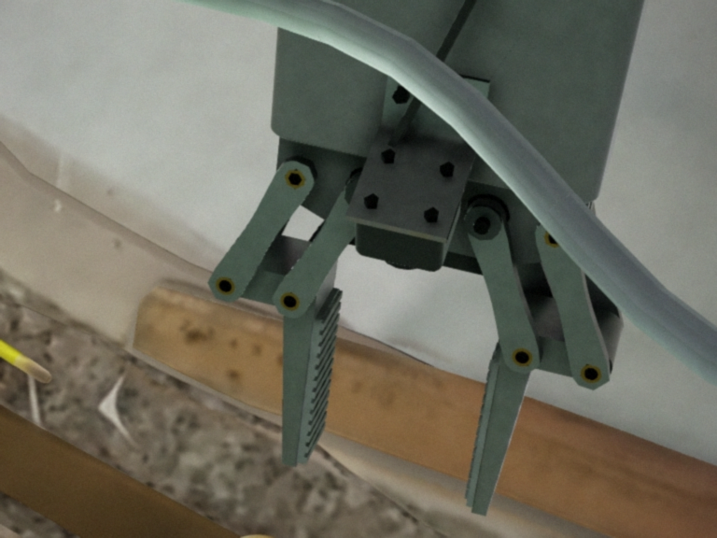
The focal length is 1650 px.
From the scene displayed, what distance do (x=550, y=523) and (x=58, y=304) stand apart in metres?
0.208

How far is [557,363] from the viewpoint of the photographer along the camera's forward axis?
0.479 metres

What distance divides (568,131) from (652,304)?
180mm

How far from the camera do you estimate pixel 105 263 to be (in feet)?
2.134

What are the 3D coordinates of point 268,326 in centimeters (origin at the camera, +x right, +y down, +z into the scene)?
(-3.4, 2.2, 63.0)

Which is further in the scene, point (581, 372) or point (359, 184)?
point (581, 372)

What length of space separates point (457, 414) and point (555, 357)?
0.136 metres

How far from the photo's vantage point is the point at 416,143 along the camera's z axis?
439 mm

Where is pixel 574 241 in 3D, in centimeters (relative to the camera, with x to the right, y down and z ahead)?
(3.5, -0.5, 27.0)

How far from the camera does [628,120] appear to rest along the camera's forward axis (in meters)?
0.652

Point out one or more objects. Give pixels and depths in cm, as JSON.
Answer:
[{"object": "grey cord", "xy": [664, 306], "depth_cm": 26.0}, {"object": "yellow pencil", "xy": [29, 366], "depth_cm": 63.1}]

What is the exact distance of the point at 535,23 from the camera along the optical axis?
1.390 ft

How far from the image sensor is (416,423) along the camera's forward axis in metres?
0.610

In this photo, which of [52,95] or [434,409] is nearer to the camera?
[434,409]

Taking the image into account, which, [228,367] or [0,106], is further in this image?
[0,106]

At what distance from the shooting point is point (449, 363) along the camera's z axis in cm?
61.8

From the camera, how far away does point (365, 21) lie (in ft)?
0.966

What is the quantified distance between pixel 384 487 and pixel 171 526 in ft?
0.259
